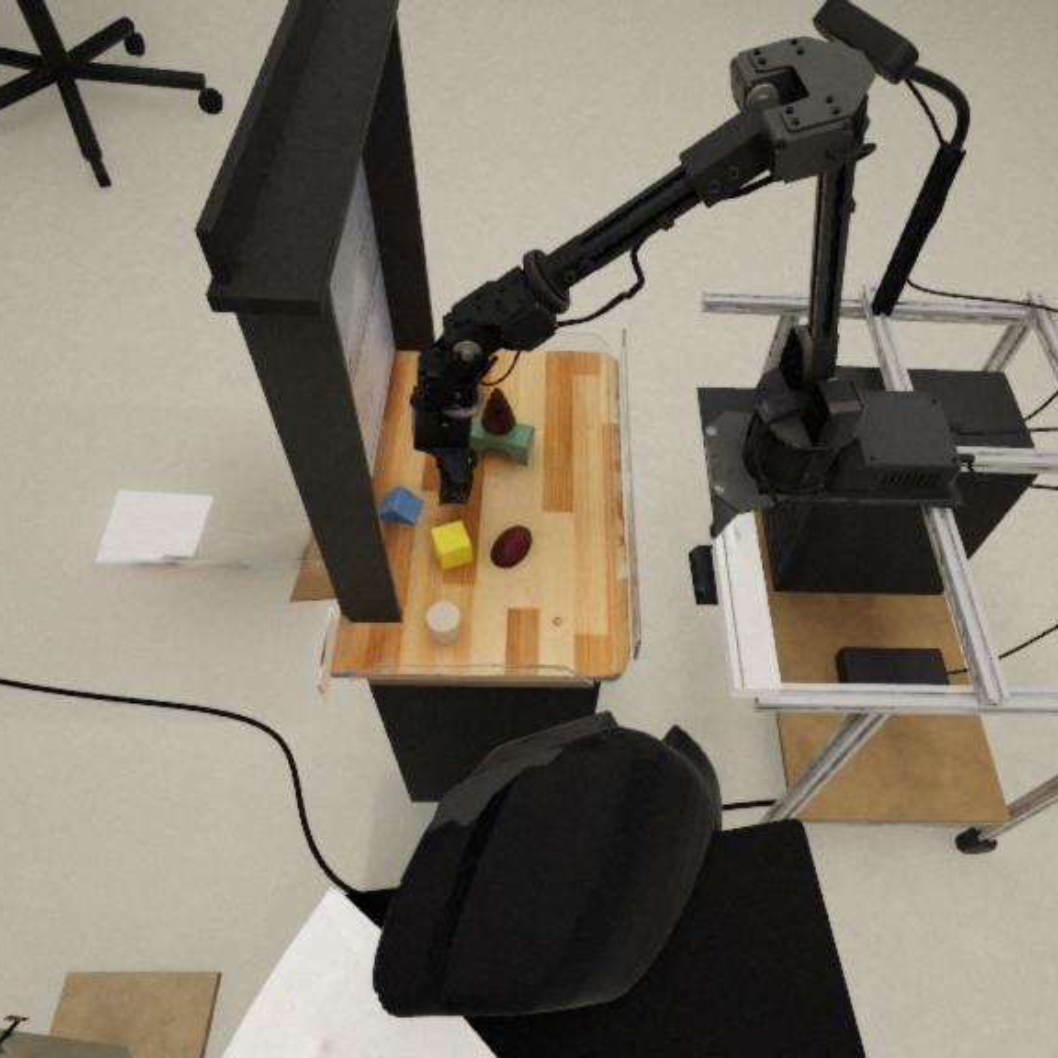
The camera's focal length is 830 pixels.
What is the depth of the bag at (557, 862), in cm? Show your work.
Physical size: about 20.2 cm
Edge pixels: (481, 1015), (625, 727)
Size in the image = sqrt((625 - 481)^2 + (1015 - 727)^2) = 322 px
Depth = focal length * physical size / size in the image = 830 * 20.2 / 322 = 52.1 cm
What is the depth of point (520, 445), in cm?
81.5
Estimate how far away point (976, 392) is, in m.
1.04
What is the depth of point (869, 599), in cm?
121.0
